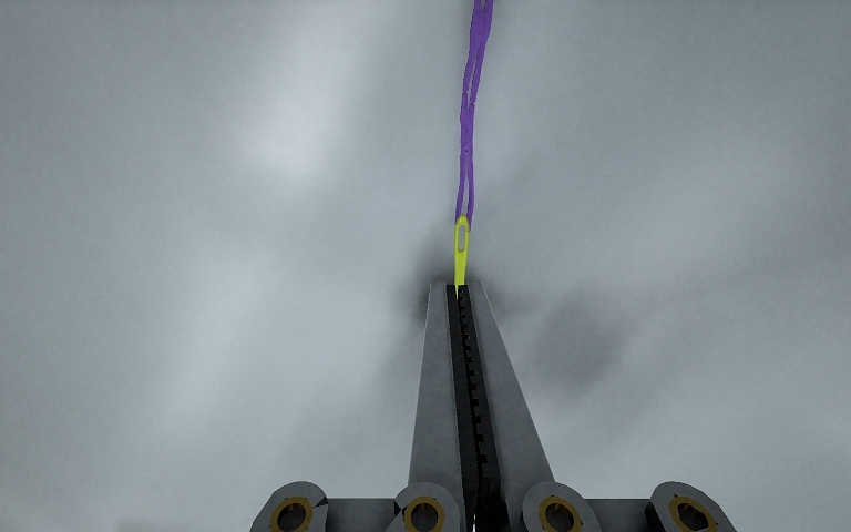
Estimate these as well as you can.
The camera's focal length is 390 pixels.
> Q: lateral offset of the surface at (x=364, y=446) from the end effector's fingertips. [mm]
Left 36mm.
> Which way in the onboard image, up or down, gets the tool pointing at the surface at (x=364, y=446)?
Down.
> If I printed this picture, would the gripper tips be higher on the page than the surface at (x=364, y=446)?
Yes.
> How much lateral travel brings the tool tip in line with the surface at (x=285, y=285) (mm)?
Left 55mm.
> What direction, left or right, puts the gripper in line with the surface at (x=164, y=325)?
Left.
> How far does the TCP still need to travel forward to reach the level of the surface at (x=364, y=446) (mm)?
6mm.
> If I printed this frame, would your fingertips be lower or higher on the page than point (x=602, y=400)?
Higher.
